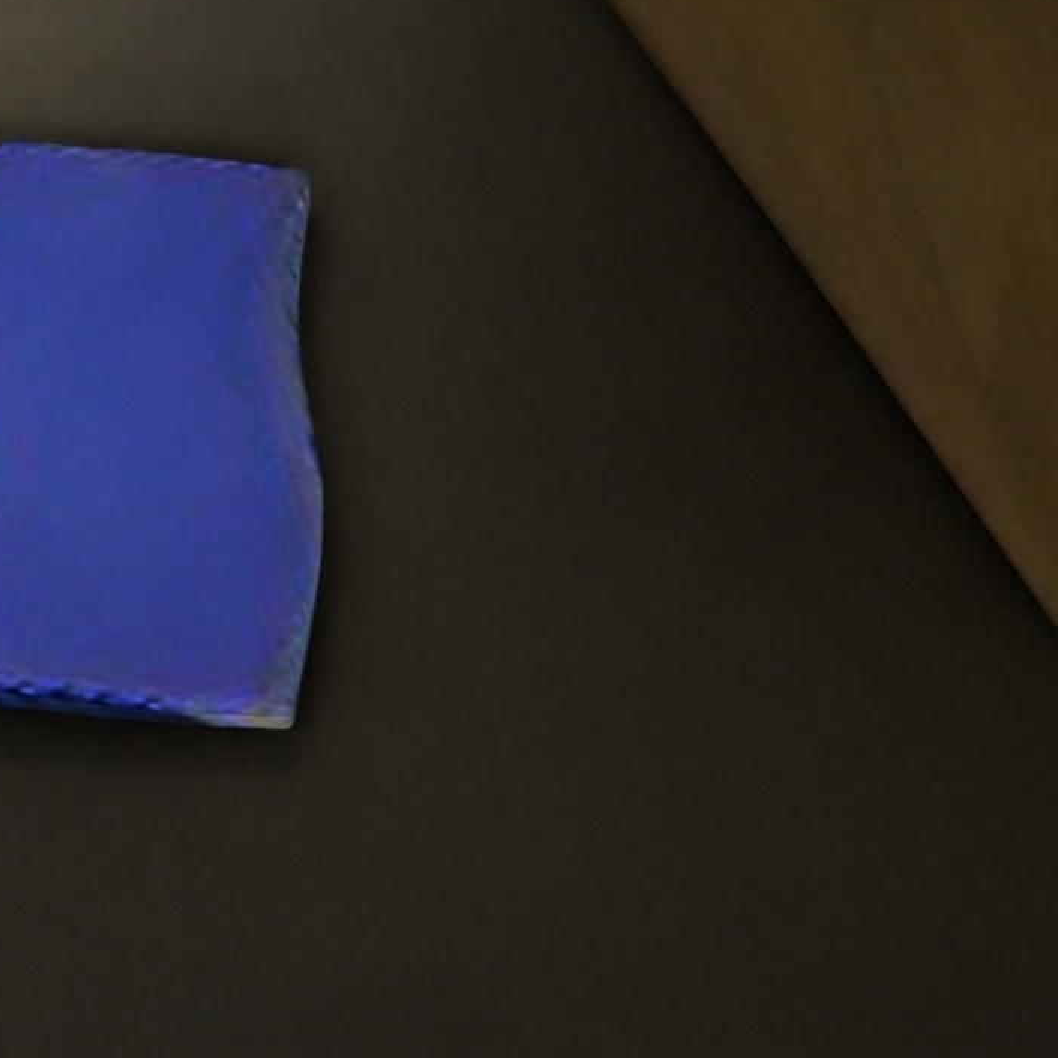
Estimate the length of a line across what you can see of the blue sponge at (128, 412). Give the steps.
Real size: about 11.7 cm
Edge pixels: (123, 718), (133, 150)
Size in the image = sqrt((133 - 123)^2 + (718 - 150)^2) = 568 px
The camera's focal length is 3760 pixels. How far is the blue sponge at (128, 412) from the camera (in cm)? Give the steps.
Depth = focal length * real size / size in the image = 3760 * 11.7 / 568 = 77.5 cm
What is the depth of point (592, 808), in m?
0.732
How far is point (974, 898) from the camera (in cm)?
72.6
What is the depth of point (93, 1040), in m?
0.717
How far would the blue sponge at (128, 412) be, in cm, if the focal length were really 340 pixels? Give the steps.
Depth = focal length * real size / size in the image = 340 * 11.7 / 568 = 7.0 cm
